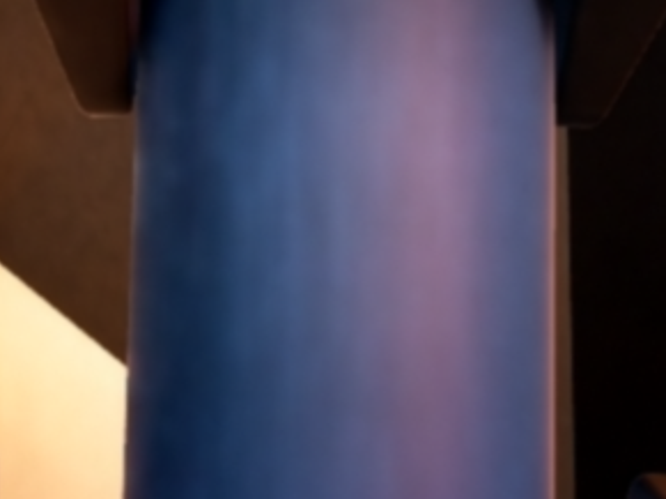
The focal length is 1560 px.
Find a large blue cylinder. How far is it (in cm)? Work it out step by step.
Position in the image: (313, 72)
Opposite edges: (133, 201), (553, 202)
Apparent size = √((553 − 133)² + (202 − 201)²) = 420 px
Real size ≈ 3.1 cm
Distance from the camera = focal length × real size ÷ apparent size = 1560 × 3.1 ÷ 420 = 11.5 cm
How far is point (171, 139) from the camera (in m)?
0.114
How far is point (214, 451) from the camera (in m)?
0.107
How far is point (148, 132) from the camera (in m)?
0.117
